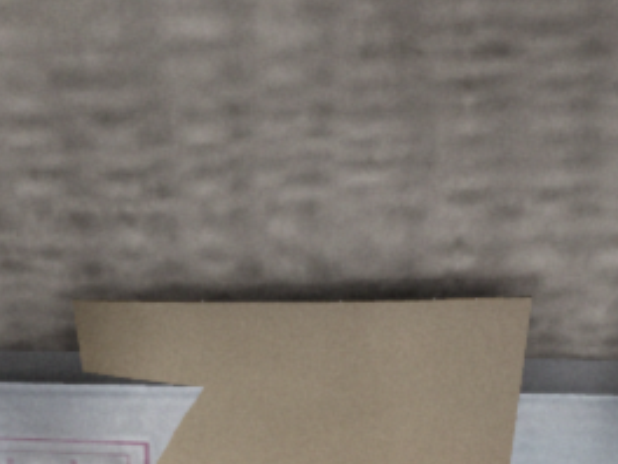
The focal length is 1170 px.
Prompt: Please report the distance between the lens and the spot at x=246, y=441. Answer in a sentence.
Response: From where the picture was taken, the spot at x=246, y=441 is about 17.5 cm away.

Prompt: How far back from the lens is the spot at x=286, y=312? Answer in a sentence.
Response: The estimated depth of the spot at x=286, y=312 from the camera is 16.2 cm.

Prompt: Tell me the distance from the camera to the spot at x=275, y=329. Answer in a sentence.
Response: The camera is separated from the spot at x=275, y=329 by 16.4 cm.

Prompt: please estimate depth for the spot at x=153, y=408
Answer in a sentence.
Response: The spot at x=153, y=408 lies at roughly 17.2 cm from the camera.

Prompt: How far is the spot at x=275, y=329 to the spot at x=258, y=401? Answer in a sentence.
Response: Measured point to point, the spot at x=275, y=329 and the spot at x=258, y=401 are 1.4 cm apart.

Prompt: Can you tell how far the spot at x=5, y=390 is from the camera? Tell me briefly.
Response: The spot at x=5, y=390 sits 16.9 cm from the camera.

